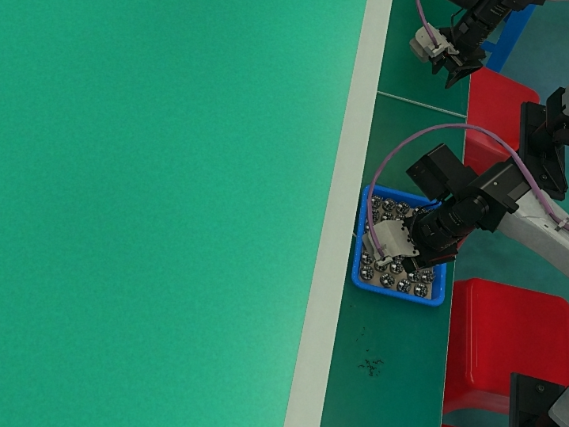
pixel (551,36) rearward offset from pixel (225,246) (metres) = 2.06
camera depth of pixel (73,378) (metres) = 0.50
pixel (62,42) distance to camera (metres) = 0.63
